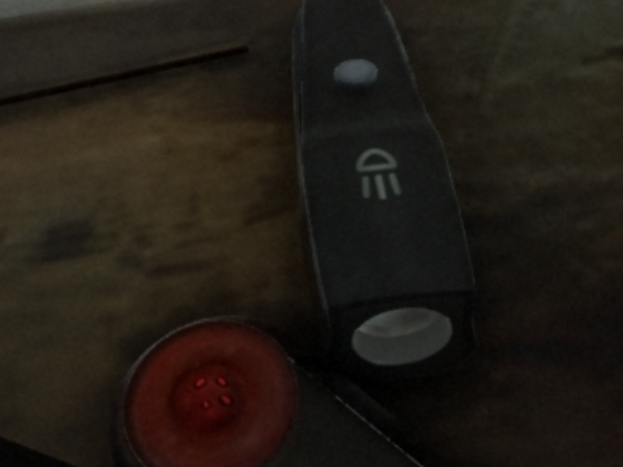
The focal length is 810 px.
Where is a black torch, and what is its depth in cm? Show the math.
Pixel: (375, 164)
Edges: (300, 200), (449, 170)
Apparent size = sqrt((449 - 300)**2 + (200 - 170)**2) = 152 px
Physical size ~ 3.1 cm
Depth = focal length * physical size / apparent size = 810 * 3.1 / 152 = 16.5 cm
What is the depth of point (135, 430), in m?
0.141
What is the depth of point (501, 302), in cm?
18.2
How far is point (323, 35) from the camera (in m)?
0.198
